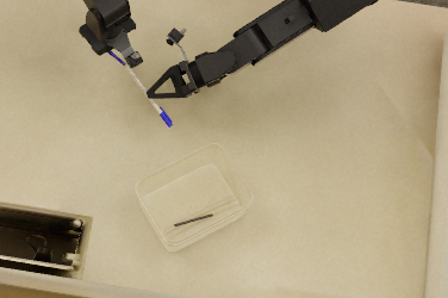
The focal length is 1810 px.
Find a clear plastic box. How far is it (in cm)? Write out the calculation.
Position in the image: (169, 194)
Edges: (148, 220), (239, 172)
Apparent span = sqrt((239 - 148)^2 + (220 - 172)^2) = 103 px
True span ≈ 21.2 cm
Depth = focal length * true span / apparent span = 1810 * 21.2 / 103 = 372.5 cm
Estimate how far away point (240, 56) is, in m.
3.689
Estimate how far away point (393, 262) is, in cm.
368.2
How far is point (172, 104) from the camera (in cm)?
383.2
